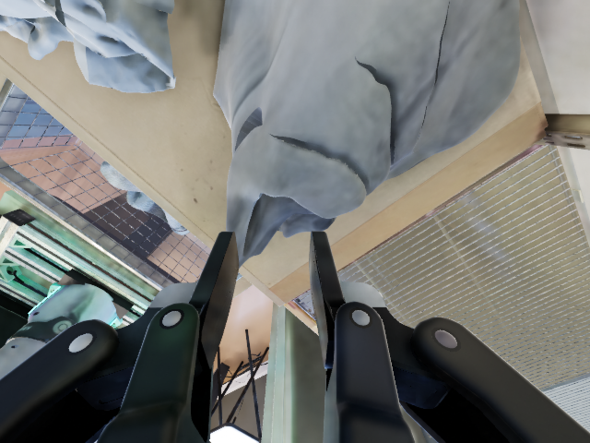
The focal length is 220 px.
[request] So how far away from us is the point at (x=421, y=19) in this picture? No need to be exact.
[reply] 0.16 m
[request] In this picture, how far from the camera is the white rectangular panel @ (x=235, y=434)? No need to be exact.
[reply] 1.31 m
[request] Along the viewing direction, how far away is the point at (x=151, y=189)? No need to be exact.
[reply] 0.29 m
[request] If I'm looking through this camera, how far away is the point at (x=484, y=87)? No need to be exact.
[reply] 0.22 m
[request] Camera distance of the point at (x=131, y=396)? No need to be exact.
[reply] 0.04 m
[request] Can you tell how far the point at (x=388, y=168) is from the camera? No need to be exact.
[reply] 0.18 m
